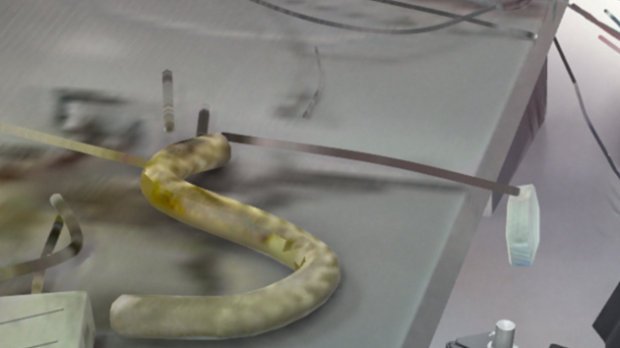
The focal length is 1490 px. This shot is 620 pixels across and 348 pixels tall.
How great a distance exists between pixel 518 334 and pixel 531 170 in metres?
0.208

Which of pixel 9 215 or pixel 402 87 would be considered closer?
pixel 9 215

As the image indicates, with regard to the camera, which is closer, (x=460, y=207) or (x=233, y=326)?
(x=233, y=326)

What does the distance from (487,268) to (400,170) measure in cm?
61.7

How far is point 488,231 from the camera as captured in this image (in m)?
1.034

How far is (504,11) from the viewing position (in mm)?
472

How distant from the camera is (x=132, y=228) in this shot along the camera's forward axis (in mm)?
372

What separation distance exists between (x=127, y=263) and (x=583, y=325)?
2.019 feet

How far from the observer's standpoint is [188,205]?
14.11 inches

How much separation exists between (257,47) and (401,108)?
2.50 inches

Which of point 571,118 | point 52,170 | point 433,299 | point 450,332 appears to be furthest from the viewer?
point 571,118

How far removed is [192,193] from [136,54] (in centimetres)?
11.4

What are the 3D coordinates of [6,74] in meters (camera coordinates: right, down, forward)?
(-0.093, -0.031, 0.457)

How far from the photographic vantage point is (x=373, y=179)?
0.385 meters

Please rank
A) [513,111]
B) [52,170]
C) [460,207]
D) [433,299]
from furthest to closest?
[513,111], [52,170], [460,207], [433,299]

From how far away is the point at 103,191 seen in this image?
38.9 cm

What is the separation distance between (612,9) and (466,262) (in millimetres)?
440

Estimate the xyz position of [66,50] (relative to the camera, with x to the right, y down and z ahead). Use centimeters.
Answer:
(-7.7, -3.9, 46.9)

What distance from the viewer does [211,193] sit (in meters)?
0.360

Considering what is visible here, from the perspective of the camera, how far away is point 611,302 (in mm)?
636

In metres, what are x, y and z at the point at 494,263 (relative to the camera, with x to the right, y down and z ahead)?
(0.124, 0.061, 0.998)

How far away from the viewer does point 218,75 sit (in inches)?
17.55

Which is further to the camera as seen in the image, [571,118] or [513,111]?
[571,118]
